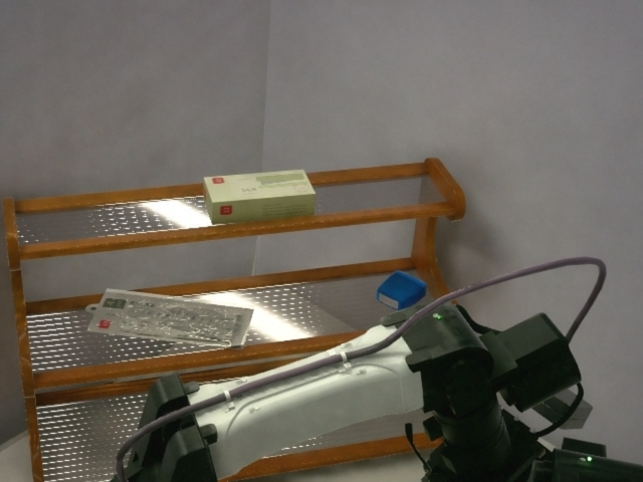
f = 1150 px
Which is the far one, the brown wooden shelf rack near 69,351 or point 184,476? brown wooden shelf rack near 69,351
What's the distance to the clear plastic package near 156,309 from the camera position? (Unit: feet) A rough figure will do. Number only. 4
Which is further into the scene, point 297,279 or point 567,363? point 297,279
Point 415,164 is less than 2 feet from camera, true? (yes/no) no
